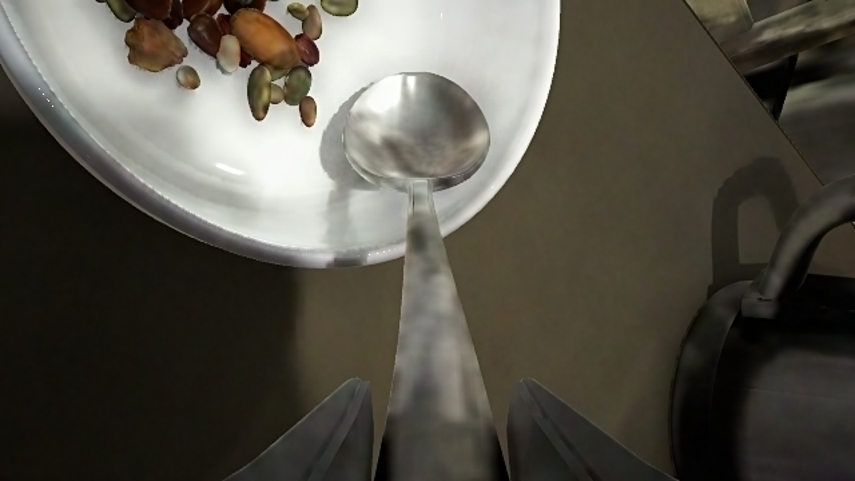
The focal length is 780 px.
Please report the left/right offset of the almond from the gripper. Use mm. 48 mm to the left
Q: how far are the fingertips from the green oval morsel at x=262, y=106 (mm)? 143 mm
From this vantage point, how far off is the almond (mm)? 224 mm
